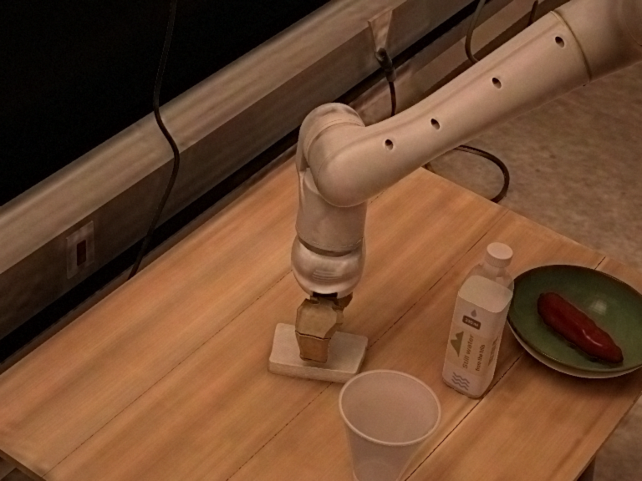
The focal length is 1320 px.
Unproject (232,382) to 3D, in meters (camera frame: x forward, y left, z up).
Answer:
(1.594, 0.107, -0.172)

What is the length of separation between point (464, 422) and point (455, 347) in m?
0.091

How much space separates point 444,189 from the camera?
6.414 ft

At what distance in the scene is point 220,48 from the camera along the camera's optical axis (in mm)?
2274

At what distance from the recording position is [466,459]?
1538 millimetres

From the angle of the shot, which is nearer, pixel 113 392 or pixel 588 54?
pixel 588 54

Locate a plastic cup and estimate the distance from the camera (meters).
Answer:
(397,413), 1.484 meters

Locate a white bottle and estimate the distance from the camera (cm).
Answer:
(476, 323), 154.8 cm

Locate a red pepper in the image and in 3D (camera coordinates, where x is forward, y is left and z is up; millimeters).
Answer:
(578, 320), at (1680, -327, -102)

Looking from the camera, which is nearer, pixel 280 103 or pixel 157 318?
pixel 157 318

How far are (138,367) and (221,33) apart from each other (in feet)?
2.734

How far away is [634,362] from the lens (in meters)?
1.657

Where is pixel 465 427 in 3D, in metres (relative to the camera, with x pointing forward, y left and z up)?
(1.579, -0.173, -0.224)

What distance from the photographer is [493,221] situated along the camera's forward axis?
190.7 cm

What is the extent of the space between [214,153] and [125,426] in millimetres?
683

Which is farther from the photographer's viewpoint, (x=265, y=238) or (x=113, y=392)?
(x=265, y=238)

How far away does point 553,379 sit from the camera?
5.448 ft

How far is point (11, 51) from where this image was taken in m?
1.814

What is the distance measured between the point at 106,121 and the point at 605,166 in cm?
124.0

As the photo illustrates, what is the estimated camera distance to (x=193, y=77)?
2214 millimetres
